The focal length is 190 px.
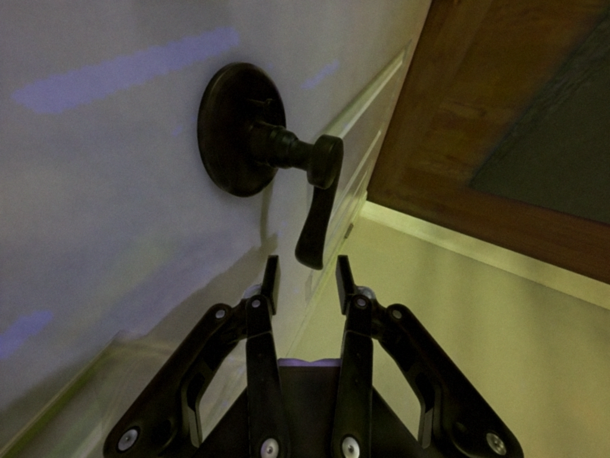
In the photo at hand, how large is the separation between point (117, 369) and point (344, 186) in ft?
1.334

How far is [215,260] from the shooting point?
12.1 cm

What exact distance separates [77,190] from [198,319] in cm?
10.4

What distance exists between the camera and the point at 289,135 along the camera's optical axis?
0.305 ft

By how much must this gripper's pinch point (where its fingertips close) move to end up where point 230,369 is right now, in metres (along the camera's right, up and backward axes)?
(-0.100, -0.157, -0.095)

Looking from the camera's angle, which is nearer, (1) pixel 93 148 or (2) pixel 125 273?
(1) pixel 93 148

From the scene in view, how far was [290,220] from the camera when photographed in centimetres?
20.9

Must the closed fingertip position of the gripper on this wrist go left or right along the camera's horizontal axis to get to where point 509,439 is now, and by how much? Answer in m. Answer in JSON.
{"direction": "right", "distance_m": 0.066}

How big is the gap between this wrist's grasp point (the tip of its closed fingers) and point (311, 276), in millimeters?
383

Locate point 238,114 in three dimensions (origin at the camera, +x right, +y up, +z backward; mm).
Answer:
(-31, 53, -88)

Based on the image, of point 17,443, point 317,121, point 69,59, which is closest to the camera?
point 69,59

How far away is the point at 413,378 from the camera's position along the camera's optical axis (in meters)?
0.092

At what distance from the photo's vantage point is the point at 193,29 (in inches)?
2.54

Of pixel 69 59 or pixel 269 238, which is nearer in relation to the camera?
pixel 69 59

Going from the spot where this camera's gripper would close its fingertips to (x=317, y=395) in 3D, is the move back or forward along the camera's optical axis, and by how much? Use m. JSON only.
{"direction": "back", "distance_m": 0.078}

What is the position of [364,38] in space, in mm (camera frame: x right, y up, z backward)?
(64, 203, -202)

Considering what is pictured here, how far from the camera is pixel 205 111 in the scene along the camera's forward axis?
0.076 meters

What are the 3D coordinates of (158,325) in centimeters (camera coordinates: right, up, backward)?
(-7.7, -5.1, -10.0)

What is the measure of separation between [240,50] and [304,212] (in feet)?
0.565

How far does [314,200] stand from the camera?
0.114 metres

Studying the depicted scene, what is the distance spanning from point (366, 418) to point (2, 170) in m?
0.120

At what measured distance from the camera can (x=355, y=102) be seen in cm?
28.5

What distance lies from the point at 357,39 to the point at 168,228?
0.241m

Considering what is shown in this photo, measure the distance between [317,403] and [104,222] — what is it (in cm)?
10.0

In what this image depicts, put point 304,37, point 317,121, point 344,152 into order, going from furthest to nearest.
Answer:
point 344,152 > point 317,121 > point 304,37

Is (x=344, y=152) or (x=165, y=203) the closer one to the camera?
(x=165, y=203)

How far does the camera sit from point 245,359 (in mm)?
262
